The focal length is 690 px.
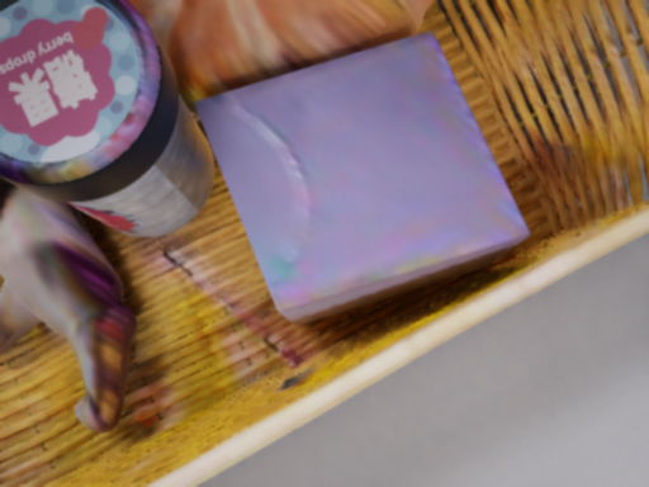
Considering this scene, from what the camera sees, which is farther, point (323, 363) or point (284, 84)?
point (323, 363)

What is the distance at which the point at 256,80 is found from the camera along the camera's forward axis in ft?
0.673

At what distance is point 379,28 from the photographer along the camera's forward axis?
19.8cm

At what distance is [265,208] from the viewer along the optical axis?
17.1 cm

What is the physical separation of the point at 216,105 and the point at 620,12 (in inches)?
4.46

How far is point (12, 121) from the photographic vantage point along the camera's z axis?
0.151 metres

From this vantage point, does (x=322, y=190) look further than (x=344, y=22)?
No

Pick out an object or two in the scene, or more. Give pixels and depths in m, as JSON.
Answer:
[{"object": "purple block", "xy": [380, 123], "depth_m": 0.173}]

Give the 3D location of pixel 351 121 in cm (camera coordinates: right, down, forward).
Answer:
(0.7, -3.1, 17.4)

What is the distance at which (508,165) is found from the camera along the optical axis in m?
0.231

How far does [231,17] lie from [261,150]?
0.165ft

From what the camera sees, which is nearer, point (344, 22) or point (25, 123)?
point (25, 123)

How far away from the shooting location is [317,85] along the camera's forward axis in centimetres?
17.6

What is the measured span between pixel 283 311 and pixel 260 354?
6.0 cm

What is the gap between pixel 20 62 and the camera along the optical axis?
0.502 feet

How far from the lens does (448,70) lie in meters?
0.175

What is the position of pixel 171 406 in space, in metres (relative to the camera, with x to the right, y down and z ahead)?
(-0.049, 0.052, 0.221)
